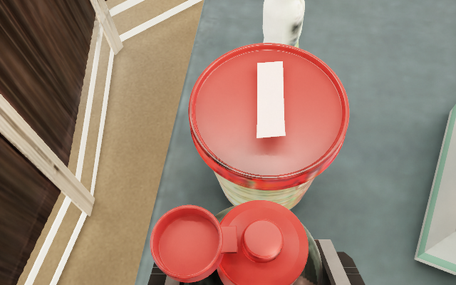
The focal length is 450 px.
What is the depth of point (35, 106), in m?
0.896
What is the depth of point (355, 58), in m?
0.487
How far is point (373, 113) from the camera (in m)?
0.455
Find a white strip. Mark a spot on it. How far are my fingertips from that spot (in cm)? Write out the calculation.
Where the fingertips would meet: at (252, 264), depth: about 18.2 cm
White strip: at (273, 87), depth: about 32.3 cm
Forward = object depth - fingertip depth = 32.3 - 18.2 = 14.1 cm
Right of the fingertips: about 2.3 cm
Down from the fingertips: about -9.0 cm
Total distance = sqrt(forward^2 + right^2 + down^2) = sqrt(14.1^2 + 2.3^2 + (-9.0)^2) = 16.9 cm
